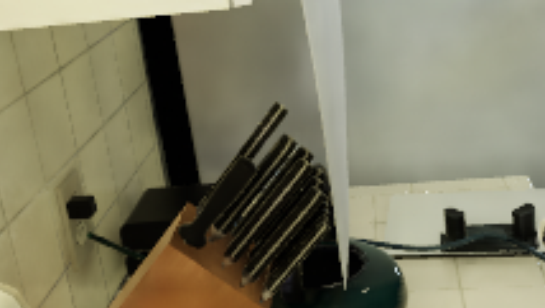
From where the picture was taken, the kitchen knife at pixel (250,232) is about 0.79 metres away.
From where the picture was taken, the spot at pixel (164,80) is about 1.42 metres away.
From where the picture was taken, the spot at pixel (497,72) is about 1.34 metres away.
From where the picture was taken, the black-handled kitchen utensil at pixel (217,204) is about 0.77 metres away.
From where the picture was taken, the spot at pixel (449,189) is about 1.37 metres away.
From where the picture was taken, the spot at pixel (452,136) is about 1.38 metres away.
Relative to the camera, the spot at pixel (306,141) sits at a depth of 1.42 metres.
